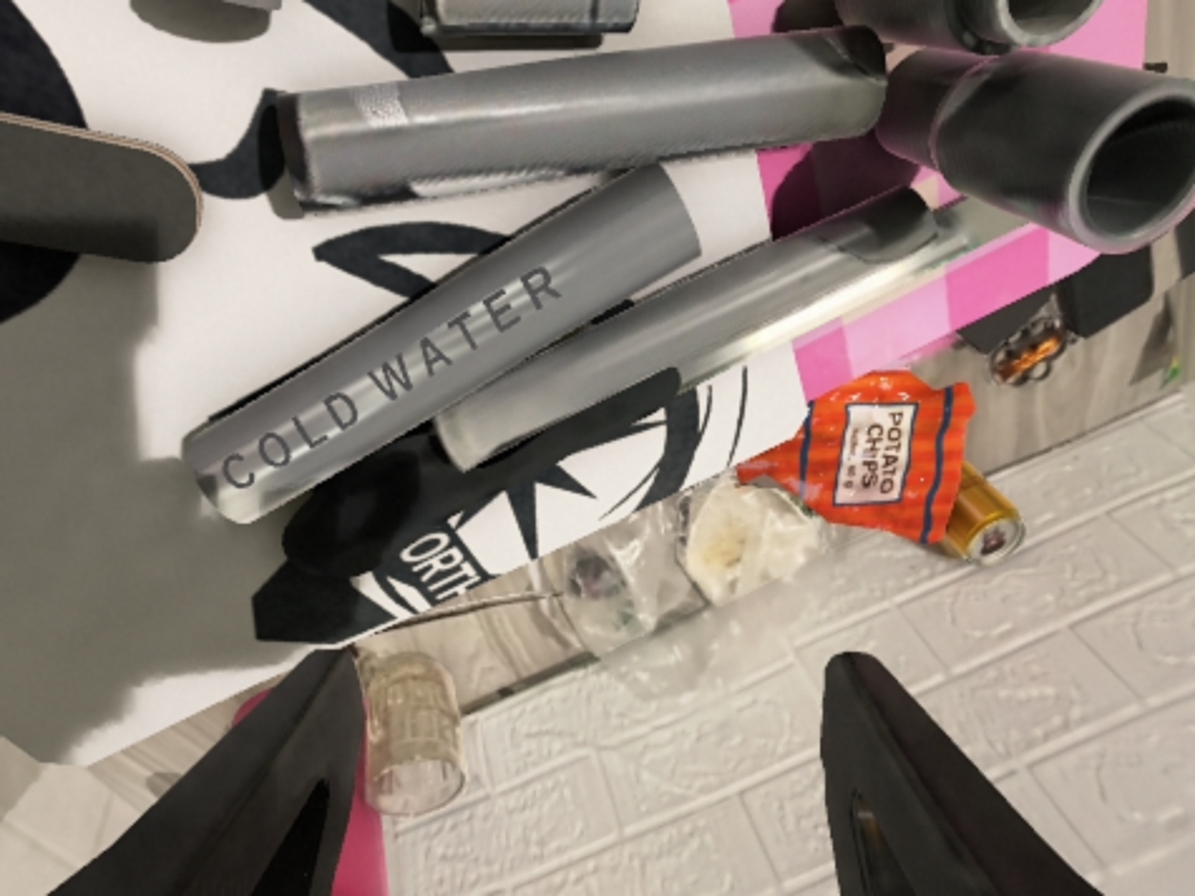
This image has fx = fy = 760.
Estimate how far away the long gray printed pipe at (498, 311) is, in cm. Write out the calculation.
Physical size ~ 14.9 cm
Edges: (201, 490), (684, 201)
Size in the image = sqrt((684 - 201)**2 + (490 - 201)**2) = 563 px
Distance = focal length * physical size / size in the image = 760 * 14.9 / 563 = 20.1 cm
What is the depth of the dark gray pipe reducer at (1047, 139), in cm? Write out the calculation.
Physical size ~ 3.7 cm
Edges: (1031, 222), (1064, 55)
Size in the image = sqrt((1064 - 1031)**2 + (222 - 55)**2) = 170 px
Distance = focal length * physical size / size in the image = 760 * 3.7 / 170 = 16.5 cm
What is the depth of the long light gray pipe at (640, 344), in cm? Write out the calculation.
Physical size ~ 15.6 cm
Edges: (440, 440), (928, 208)
Size in the image = sqrt((928 - 440)**2 + (440 - 208)**2) = 540 px
Distance = focal length * physical size / size in the image = 760 * 15.6 / 540 = 22.0 cm
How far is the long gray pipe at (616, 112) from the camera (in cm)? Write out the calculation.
Physical size ~ 14.5 cm
Edges: (284, 155), (888, 78)
Size in the image = sqrt((888 - 284)**2 + (155 - 78)**2) = 609 px
Distance = focal length * physical size / size in the image = 760 * 14.5 / 609 = 18.1 cm
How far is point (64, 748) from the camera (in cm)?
28.5
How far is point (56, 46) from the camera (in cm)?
17.1
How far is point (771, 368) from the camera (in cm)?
26.2
